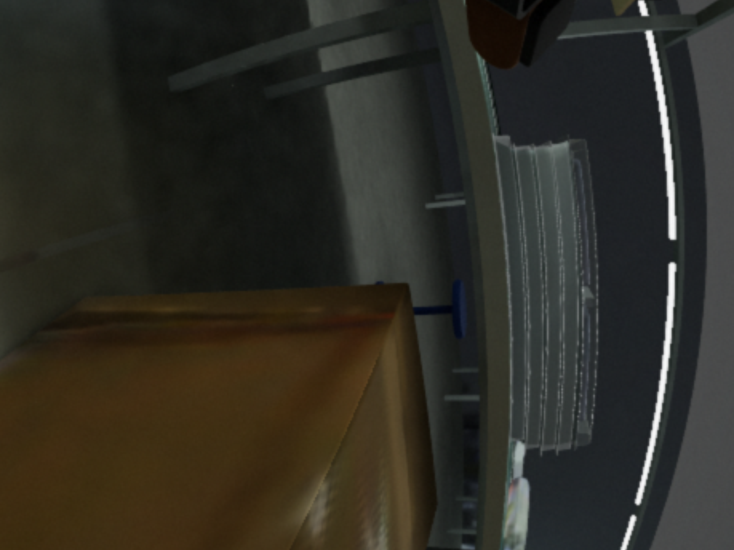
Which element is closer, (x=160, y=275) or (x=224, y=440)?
(x=224, y=440)

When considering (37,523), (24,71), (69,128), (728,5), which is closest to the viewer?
(37,523)

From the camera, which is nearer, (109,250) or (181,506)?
(181,506)

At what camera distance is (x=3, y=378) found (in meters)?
0.533

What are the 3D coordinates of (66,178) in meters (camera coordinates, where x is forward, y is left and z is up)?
(0.742, 0.559, 0.183)

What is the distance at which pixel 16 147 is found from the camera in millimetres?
631

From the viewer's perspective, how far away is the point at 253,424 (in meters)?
0.393

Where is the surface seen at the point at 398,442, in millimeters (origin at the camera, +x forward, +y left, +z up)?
(517, -41, -190)

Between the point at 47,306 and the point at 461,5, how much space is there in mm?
792

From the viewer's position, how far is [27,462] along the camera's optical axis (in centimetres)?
36.3

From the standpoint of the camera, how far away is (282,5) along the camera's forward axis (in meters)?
1.678

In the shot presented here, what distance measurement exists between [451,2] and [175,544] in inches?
21.23

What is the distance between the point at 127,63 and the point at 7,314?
0.627m

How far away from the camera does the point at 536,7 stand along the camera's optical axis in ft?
0.293

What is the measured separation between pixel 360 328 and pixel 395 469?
16.7 cm

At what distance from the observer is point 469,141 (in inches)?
18.03

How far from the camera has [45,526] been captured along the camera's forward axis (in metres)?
0.288
